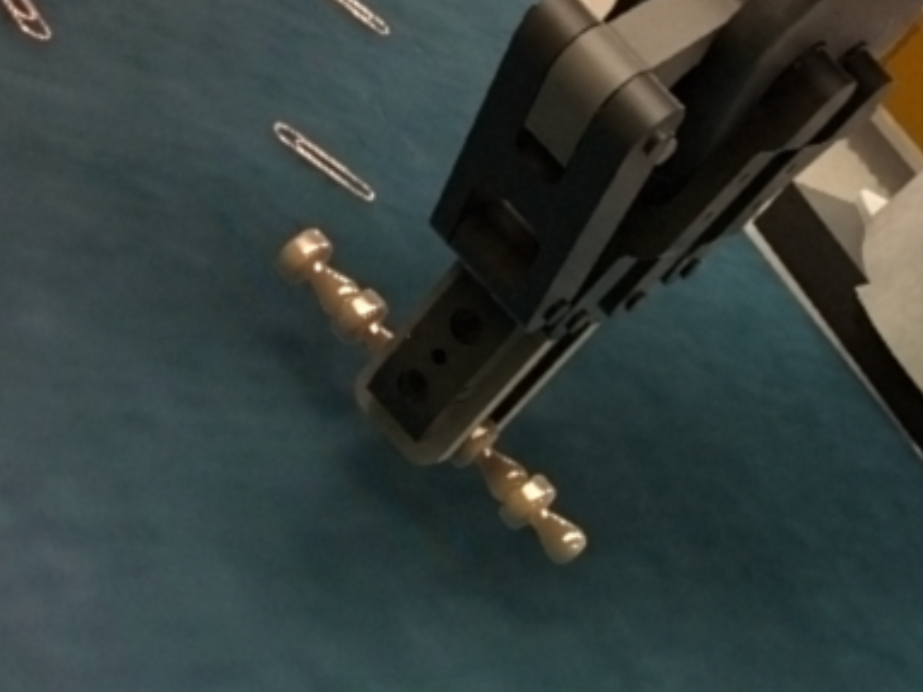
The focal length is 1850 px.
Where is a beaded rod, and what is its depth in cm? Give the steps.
Pixel: (528, 500)
Edges: (469, 439), (575, 555)
Apparent size = √((575 - 469)² + (555 - 439)²) = 157 px
Real size ≈ 3.0 cm
Depth = focal length × real size / apparent size = 1850 × 3.0 / 157 = 35.4 cm
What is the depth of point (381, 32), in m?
0.518
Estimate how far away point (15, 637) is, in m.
0.266
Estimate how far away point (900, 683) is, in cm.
46.8
